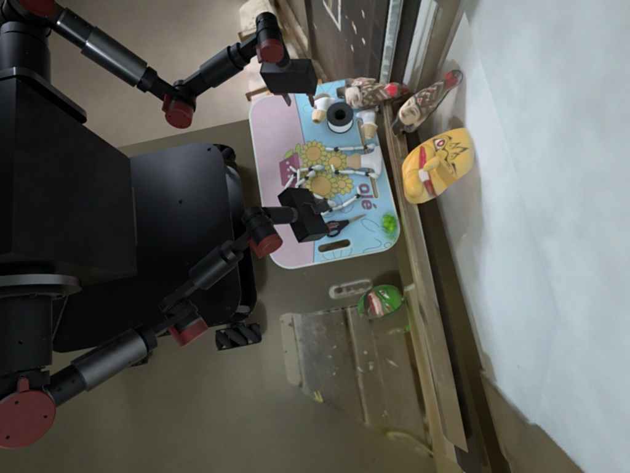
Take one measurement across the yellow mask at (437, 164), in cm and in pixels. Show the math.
Real size ≈ 14.0 cm
Opposite edges: (420, 144), (452, 183)
Size in pixels = √((452 - 420)² + (183 - 144)²) = 50 px
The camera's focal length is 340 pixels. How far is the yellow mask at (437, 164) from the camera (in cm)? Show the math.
Distance from the camera = focal length × real size / size in pixels = 340 × 14.0 / 50 = 95.2 cm
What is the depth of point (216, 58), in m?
0.816
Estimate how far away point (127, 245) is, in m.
0.759
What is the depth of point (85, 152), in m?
0.684
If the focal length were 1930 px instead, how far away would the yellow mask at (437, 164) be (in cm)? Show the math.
Distance from the camera = focal length × real size / size in pixels = 1930 × 14.0 / 50 = 540.4 cm
